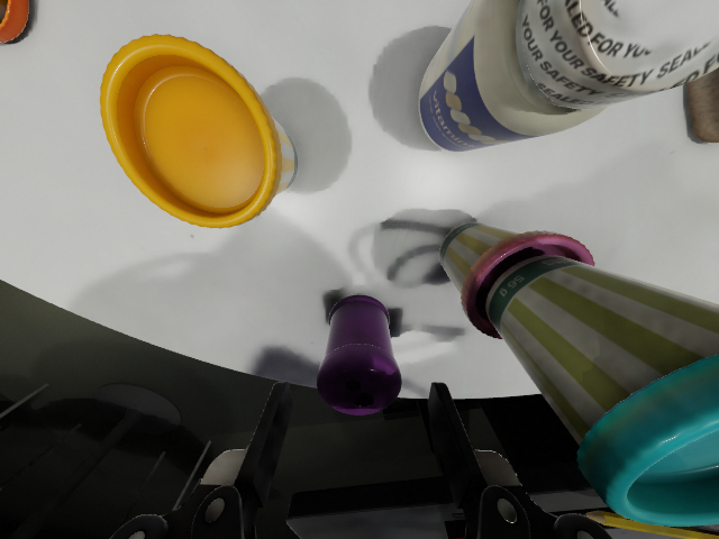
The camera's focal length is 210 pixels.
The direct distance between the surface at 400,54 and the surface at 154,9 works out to 0.109 m.
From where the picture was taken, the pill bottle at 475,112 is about 0.064 m away.
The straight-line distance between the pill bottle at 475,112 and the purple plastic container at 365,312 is 0.109 m.
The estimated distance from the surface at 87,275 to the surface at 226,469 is 0.173 m.
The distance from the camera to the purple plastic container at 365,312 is 0.135 m.
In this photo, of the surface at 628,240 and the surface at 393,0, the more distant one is the surface at 628,240.
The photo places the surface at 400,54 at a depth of 0.097 m.
